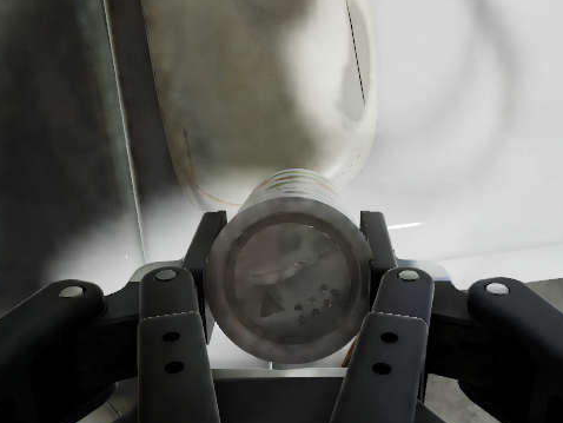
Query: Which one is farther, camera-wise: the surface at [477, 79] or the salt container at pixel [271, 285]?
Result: surface at [477, 79]
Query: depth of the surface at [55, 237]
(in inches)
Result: 15.3
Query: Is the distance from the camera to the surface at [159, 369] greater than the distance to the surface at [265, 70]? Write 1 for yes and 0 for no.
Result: 0
